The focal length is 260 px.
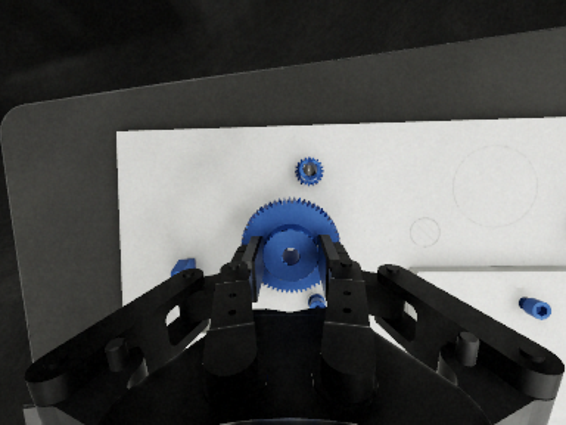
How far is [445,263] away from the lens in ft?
0.65

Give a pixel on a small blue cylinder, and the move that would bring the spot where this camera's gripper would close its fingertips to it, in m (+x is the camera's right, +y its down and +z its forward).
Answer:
(543, 310), offset (0.170, 0.041, 0.018)

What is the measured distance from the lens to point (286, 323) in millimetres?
80

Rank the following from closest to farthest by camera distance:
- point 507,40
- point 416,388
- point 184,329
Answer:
point 416,388 → point 184,329 → point 507,40

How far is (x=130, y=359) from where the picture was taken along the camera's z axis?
0.256ft

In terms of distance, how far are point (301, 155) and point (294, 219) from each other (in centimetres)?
6.8

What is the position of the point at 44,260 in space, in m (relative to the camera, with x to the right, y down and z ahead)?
(-0.204, 0.041, 0.228)

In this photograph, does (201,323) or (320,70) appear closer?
(201,323)

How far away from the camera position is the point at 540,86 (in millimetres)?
197

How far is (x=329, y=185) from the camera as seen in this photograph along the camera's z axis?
20.4 cm

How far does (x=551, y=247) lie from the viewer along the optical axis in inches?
7.63

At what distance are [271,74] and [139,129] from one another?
0.12 metres

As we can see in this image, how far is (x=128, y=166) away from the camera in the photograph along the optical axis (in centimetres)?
21.4

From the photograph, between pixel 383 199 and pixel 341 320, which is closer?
pixel 341 320

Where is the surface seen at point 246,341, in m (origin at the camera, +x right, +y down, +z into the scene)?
(-0.008, 0.031, 0.062)

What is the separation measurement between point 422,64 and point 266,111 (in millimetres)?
128

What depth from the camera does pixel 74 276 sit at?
0.23 m

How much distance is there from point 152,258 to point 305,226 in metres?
0.14
